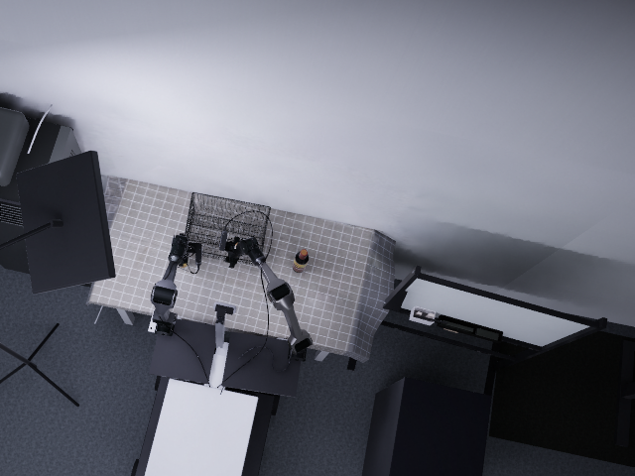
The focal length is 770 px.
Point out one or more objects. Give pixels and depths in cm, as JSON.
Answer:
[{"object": "black wire rack", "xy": [192, 204], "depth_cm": 354.0}]

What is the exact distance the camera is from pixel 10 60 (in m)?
2.722

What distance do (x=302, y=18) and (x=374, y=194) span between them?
124.9 centimetres

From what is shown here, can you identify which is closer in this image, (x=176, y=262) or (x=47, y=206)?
(x=47, y=206)

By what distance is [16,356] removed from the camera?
349.2 centimetres

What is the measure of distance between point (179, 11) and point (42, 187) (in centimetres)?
75.9

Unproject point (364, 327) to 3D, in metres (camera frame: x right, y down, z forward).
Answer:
(0.221, 0.421, 3.611)

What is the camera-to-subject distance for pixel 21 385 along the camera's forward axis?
4.026 metres

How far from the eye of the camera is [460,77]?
7.635ft

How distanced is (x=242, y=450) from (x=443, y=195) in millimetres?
1388

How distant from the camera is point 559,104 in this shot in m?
2.375

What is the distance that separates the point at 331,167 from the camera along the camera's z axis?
3112 millimetres

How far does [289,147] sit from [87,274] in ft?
3.138

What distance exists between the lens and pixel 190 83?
2.655 m

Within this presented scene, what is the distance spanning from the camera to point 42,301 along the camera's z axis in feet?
13.669

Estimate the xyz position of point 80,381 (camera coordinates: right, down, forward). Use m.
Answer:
(-1.250, 0.757, 4.068)

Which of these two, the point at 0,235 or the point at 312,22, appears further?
the point at 0,235
